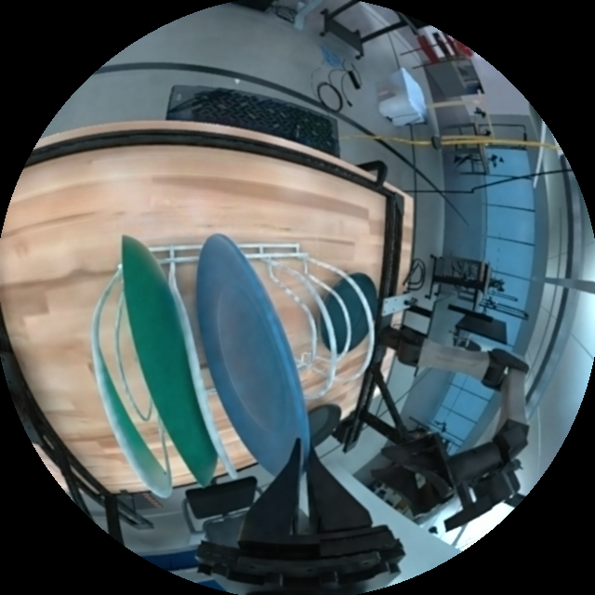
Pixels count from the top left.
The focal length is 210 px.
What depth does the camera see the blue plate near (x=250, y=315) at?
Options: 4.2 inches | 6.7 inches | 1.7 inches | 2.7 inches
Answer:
6.7 inches
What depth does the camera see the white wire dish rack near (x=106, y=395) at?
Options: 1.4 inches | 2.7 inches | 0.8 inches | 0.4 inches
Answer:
2.7 inches
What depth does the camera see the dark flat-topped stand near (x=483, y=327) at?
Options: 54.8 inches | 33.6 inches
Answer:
33.6 inches
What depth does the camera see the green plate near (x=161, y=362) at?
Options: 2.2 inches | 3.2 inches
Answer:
3.2 inches
